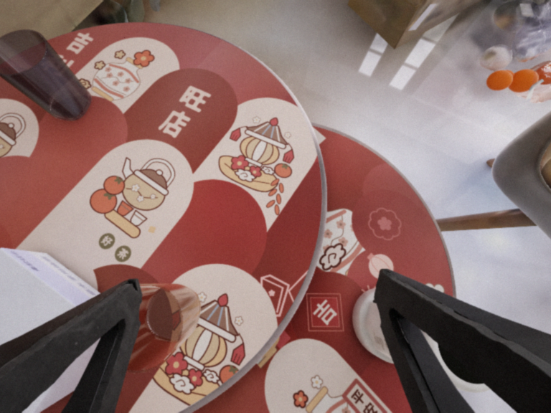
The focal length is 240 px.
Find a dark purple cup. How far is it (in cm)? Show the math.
Position in the image: (64, 92)
Edge pixels: (25, 96), (57, 53)
Apparent span = √((57 − 25)² + (96 − 53)²) = 54 px
Real span ≈ 6.8 cm
Depth = focal length × real span ÷ apparent span = 240 × 6.8 ÷ 54 = 30.2 cm
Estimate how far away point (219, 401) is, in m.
0.307
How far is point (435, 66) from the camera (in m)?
0.880
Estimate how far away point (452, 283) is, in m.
0.351
